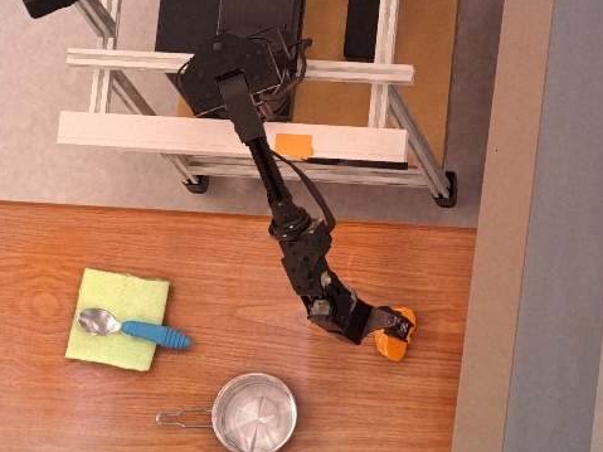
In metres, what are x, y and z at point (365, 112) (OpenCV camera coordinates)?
(0.084, -0.149, 5.063)

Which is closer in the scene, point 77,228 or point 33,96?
point 77,228

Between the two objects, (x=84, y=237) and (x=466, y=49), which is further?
(x=466, y=49)

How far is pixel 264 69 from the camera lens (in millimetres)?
4183

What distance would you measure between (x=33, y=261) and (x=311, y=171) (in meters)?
0.602

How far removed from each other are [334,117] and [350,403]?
68.6 centimetres

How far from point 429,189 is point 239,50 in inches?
40.78

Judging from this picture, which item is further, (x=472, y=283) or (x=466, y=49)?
(x=466, y=49)

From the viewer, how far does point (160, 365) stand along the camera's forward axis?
4.528m

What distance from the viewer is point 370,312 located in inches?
173.30

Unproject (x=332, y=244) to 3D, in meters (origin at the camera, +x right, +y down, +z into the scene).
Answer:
(0.037, 0.022, 4.529)

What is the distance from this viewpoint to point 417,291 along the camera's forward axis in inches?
177.09

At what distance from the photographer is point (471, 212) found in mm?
5166

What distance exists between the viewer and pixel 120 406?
4524 mm

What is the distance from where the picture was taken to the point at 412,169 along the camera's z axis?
16.560ft

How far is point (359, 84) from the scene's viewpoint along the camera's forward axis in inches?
199.75

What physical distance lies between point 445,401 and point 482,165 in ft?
2.546
